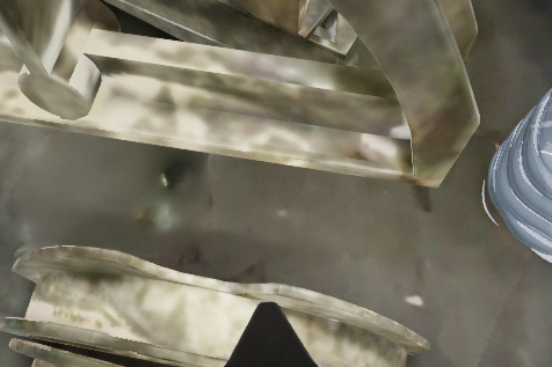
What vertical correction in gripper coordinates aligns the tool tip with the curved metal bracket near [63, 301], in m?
down 0.035
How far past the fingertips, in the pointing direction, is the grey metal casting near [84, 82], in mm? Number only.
28
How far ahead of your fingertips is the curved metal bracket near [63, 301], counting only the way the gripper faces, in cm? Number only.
5.3
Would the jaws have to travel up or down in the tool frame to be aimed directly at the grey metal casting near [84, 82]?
up
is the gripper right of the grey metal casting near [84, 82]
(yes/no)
yes
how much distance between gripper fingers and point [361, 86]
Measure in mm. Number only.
61
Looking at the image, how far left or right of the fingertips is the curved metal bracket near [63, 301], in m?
left 0.077
